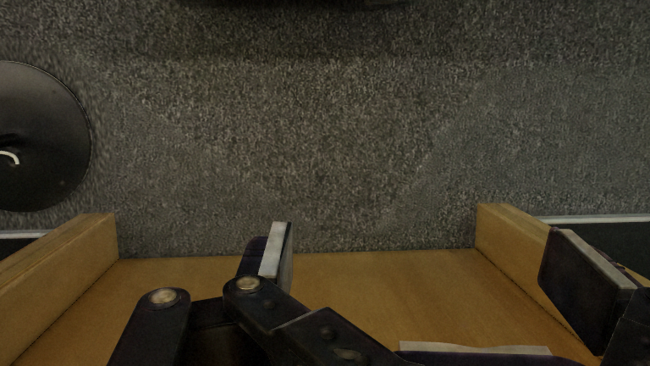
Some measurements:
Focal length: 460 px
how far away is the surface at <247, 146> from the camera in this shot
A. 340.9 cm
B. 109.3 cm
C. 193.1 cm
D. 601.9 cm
B

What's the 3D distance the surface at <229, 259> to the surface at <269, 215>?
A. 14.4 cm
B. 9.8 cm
A

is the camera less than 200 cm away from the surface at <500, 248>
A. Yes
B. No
A

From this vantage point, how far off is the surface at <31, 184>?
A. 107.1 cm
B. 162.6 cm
A

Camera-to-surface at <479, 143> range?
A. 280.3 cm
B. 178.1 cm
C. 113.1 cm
C

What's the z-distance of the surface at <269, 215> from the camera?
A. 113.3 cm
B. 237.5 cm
A

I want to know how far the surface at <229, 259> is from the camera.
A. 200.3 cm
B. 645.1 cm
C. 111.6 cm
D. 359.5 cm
C

